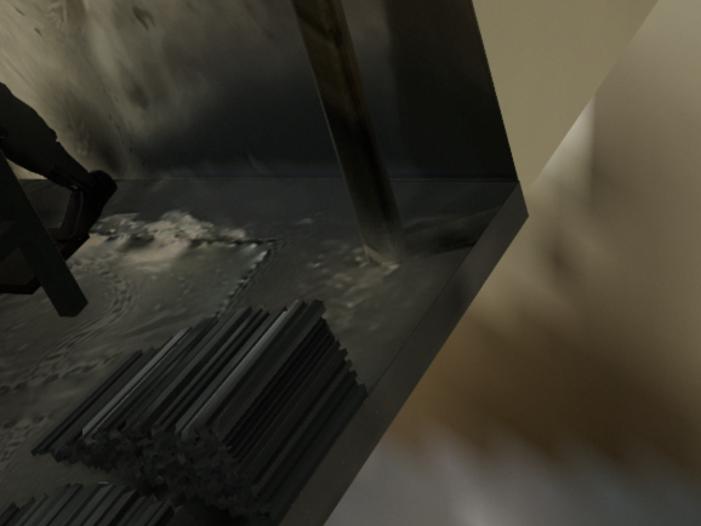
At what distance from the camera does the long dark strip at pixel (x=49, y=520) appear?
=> About 1.2 metres
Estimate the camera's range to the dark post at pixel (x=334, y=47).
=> About 1.5 metres
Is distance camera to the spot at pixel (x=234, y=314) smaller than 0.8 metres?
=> No
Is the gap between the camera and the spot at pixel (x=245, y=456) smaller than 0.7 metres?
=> No
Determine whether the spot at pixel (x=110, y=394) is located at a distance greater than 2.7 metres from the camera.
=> No
